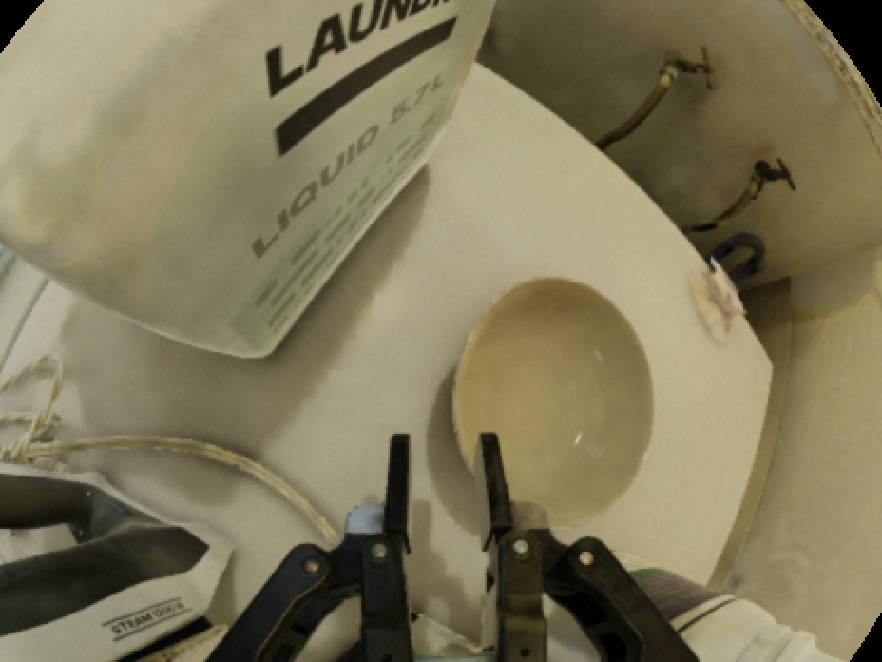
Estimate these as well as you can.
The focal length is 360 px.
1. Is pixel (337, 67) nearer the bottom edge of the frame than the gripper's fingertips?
No.
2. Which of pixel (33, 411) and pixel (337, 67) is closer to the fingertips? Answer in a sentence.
Pixel (337, 67) is nearest.
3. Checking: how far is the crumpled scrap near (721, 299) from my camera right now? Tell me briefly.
Around 28.4cm.
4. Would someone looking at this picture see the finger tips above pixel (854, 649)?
Yes.
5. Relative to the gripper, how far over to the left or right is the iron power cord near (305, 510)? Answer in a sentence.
I'd say 7.4cm to the left.
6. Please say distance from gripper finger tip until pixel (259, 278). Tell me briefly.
Estimated at 9.1cm.
